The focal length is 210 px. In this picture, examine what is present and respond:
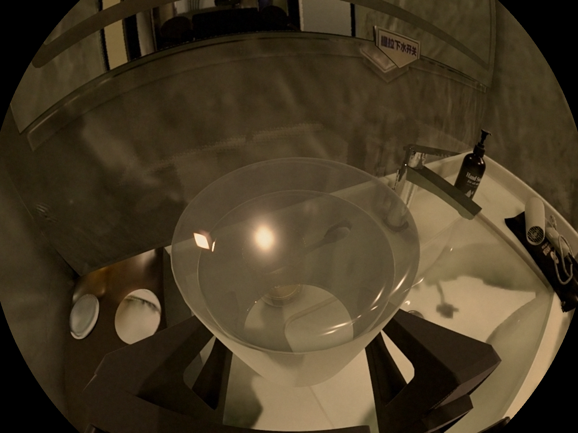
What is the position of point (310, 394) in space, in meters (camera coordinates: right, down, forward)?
(0.024, 0.198, 0.170)

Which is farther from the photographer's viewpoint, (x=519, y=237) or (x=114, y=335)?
(x=519, y=237)

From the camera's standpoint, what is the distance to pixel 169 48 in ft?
0.387

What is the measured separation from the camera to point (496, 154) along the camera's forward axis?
439 millimetres

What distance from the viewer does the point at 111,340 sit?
0.453ft

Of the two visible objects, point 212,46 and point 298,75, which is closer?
point 212,46

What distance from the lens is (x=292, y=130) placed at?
24.6 centimetres

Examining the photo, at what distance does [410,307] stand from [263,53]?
53.5 centimetres

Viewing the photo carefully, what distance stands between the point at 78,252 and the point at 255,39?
37.5 centimetres

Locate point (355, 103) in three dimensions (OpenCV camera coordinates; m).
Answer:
(0.094, -0.161, 0.253)

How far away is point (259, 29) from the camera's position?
139mm

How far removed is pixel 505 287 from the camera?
292mm

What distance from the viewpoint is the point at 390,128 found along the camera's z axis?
0.307 m

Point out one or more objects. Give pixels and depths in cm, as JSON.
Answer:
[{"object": "clear tumbler", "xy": [291, 244], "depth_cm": 3.9}, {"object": "tap lever", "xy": [431, 151], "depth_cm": 22.4}, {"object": "silver disc", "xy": [134, 314], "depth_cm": 16.5}, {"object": "black soap pump bottle", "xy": [475, 168], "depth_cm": 30.7}]

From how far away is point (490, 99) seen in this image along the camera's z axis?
0.379 meters

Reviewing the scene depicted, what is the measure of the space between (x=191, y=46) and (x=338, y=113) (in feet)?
0.664

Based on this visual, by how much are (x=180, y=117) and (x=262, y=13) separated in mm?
136

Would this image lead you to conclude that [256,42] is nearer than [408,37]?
Yes
